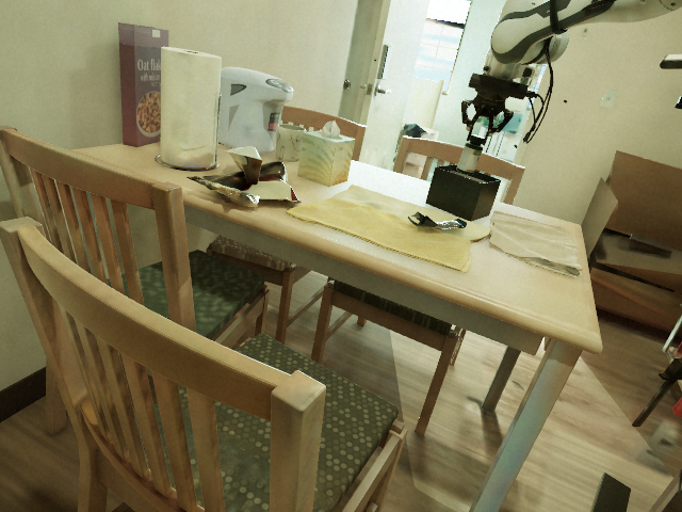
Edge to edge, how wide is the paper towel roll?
Close to 142 mm.

